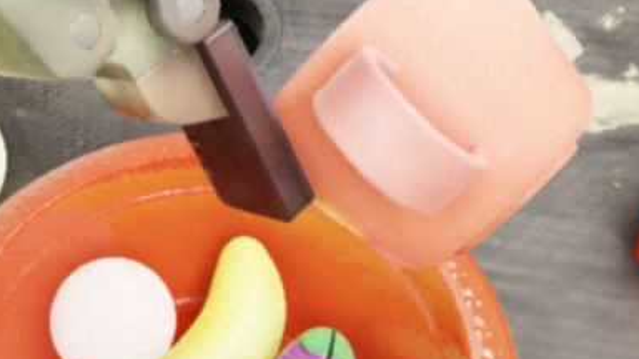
The point at <373, 39> has a depth from the camera of 17.0 cm.
A string stretched from the mug at <413, 160> to the white table tennis ball at <104, 334> would measure 18.1 cm.
Between the point at <505, 351> and the point at <147, 188>, the distance is 12.5 cm.
